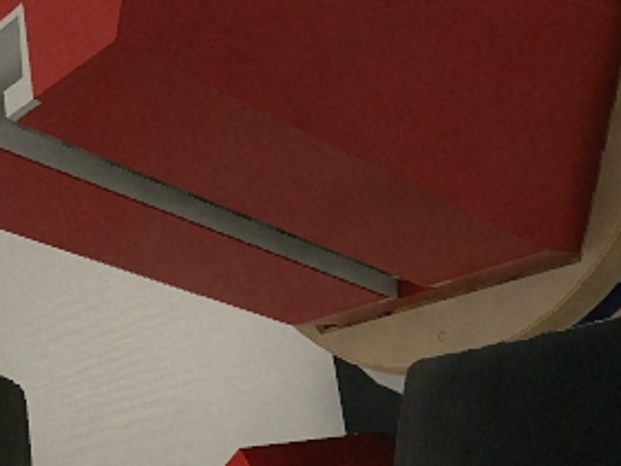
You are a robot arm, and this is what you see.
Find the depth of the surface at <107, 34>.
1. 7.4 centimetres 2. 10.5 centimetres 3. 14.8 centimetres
1. 7.4 centimetres
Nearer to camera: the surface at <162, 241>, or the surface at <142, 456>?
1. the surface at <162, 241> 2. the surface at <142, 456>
1. the surface at <162, 241>
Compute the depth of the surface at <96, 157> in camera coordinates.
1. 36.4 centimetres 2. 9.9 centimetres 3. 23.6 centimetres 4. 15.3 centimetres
2. 9.9 centimetres
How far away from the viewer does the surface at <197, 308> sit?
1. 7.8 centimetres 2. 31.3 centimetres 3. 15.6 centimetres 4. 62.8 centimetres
2. 31.3 centimetres
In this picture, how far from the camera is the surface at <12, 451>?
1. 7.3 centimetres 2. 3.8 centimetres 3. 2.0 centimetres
1. 7.3 centimetres
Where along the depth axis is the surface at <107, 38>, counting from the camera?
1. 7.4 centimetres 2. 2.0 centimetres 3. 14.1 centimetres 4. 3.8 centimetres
1. 7.4 centimetres
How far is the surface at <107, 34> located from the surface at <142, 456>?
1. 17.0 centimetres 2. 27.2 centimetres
2. 27.2 centimetres
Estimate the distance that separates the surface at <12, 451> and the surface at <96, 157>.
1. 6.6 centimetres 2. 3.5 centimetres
2. 3.5 centimetres
